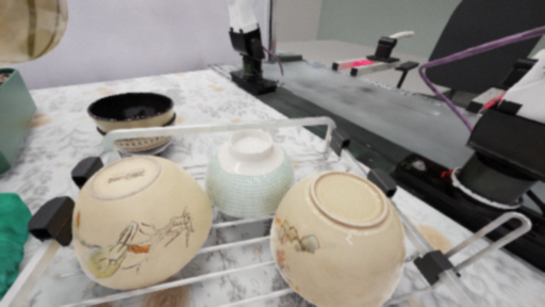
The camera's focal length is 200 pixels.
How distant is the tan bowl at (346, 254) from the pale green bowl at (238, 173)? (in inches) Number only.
4.6
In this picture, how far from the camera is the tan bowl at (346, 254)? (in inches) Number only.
5.1
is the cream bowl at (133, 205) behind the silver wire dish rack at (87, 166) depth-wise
nope
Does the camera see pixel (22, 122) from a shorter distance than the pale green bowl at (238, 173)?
nope
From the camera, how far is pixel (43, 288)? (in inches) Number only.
7.4
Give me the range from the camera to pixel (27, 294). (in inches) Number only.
5.2
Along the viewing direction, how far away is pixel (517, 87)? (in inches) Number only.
7.4
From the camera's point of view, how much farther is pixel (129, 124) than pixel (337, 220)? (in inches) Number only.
5.7
